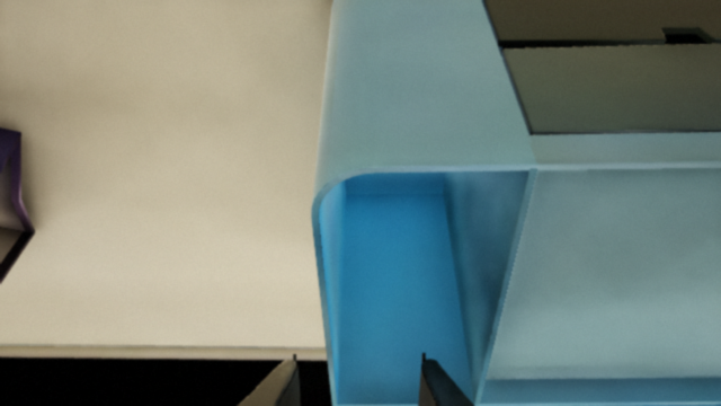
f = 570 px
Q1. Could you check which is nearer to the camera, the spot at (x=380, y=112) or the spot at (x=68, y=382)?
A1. The spot at (x=380, y=112).

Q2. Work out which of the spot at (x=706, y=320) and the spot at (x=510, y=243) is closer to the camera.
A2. The spot at (x=510, y=243).

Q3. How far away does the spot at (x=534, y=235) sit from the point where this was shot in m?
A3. 0.139 meters.

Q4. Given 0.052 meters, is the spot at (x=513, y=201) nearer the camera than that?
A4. No.

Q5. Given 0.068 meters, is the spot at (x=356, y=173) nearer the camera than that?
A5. No.

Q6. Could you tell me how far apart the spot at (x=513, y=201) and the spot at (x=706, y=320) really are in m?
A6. 0.082 meters.

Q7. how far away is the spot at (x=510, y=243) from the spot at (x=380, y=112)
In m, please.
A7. 0.042 meters.

